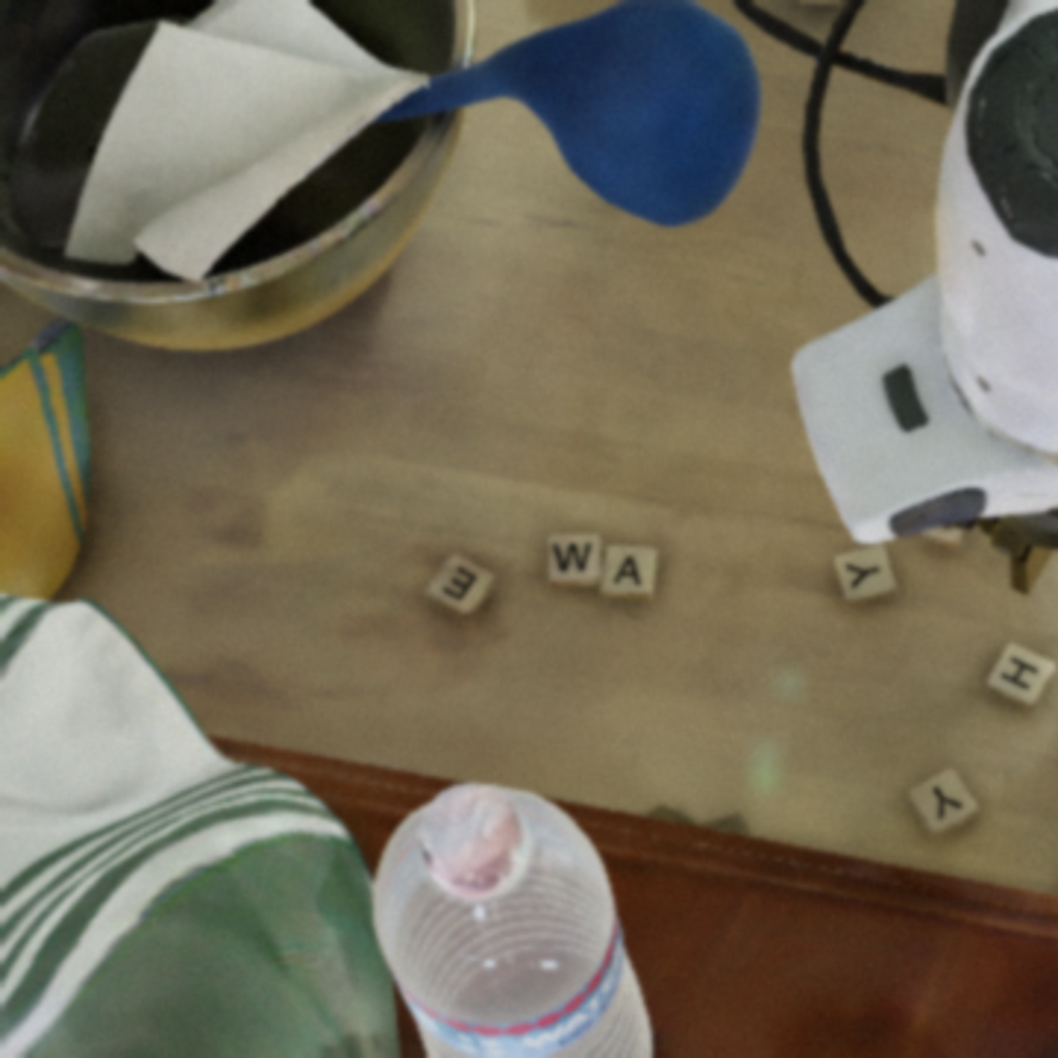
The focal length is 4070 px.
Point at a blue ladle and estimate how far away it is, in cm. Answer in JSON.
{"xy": [656, 110], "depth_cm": 137.4}
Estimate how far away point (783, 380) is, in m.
1.522
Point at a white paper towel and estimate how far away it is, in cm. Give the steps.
Location: (180, 145)
Opposite edges: (67, 242), (331, 22)
Size in pixels = √((331 - 67)² + (242 - 22)²) = 344 px
Real size ≈ 12.4 cm
Distance from the camera = focal length · real size / size in pixels = 4070 · 12.4 / 344 = 146.7 cm
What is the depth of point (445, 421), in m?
1.517
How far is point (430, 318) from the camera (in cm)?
153.5
